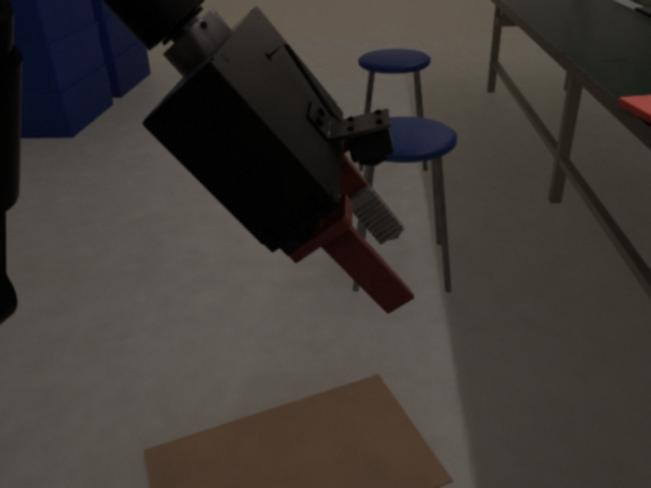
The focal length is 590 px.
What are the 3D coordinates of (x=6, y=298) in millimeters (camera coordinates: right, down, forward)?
(-213, 36, 395)

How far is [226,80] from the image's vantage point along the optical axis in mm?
251

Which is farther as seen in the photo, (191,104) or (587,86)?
(587,86)

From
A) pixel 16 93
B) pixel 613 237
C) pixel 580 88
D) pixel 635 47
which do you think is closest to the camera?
pixel 16 93

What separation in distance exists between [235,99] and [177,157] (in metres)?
0.040

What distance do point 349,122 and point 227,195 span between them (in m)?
0.095

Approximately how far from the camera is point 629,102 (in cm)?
86.0

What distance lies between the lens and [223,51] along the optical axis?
26.8cm

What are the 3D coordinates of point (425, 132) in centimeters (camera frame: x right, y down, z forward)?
(28.5, -31.7, 168.1)

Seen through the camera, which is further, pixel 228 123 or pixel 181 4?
pixel 181 4

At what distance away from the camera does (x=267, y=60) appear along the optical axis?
31.7 cm

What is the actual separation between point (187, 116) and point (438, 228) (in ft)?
5.817

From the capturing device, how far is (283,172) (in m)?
0.272

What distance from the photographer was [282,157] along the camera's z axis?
0.879ft

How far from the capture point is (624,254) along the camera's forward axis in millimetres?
1602

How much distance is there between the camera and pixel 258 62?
30.3cm

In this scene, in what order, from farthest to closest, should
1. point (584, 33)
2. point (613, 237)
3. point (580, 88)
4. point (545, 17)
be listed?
point (580, 88), point (613, 237), point (545, 17), point (584, 33)

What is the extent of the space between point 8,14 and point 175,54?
0.081 meters

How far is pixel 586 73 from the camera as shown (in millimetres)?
1045

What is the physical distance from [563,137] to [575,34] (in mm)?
856

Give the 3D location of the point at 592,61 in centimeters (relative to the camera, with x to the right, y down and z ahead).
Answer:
(50.3, -34.4, 111.0)

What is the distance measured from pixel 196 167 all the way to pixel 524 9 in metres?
1.569

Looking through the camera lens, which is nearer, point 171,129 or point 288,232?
point 171,129
